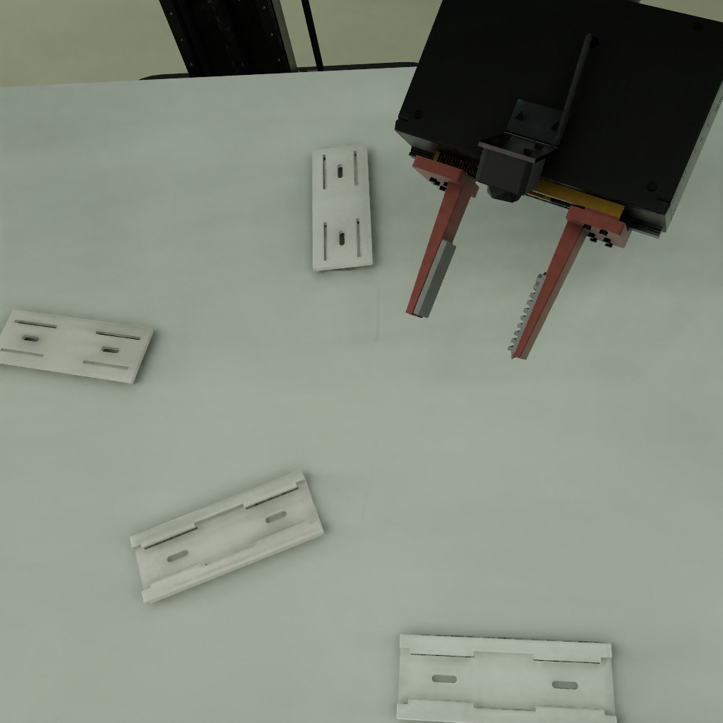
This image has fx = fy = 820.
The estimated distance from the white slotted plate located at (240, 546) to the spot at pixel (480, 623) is 141 mm.
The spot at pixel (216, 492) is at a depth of 492 mm.
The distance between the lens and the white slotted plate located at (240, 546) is 471 mm.
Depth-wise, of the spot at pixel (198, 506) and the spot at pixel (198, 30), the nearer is the spot at pixel (198, 506).
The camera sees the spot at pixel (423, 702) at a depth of 413 mm.
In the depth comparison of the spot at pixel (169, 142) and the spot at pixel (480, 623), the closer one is the spot at pixel (480, 623).
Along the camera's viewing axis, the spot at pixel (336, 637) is 442 mm out.
